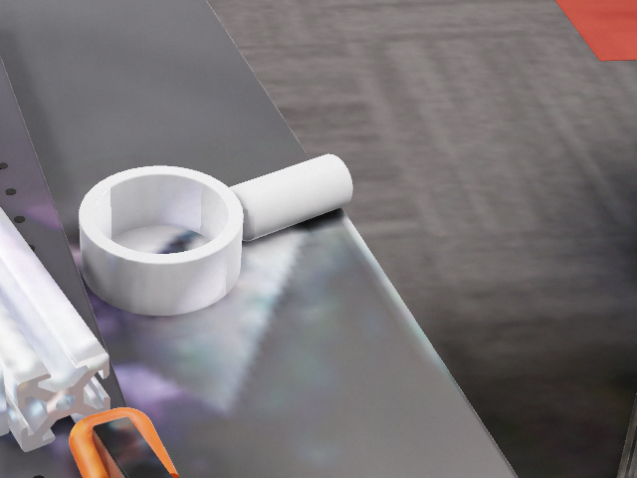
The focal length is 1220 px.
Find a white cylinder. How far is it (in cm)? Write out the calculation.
Position in the image: (303, 186)
Edges: (283, 169), (301, 221)
Span in pixels = √((301 − 283)² + (221 − 169)²) = 55 px
Actual span ≈ 3.1 cm
Depth = focal length × actual span / span in pixels = 1220 × 3.1 / 55 = 68.8 cm
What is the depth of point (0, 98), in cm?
71.9
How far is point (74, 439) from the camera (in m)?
0.502
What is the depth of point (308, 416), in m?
0.587
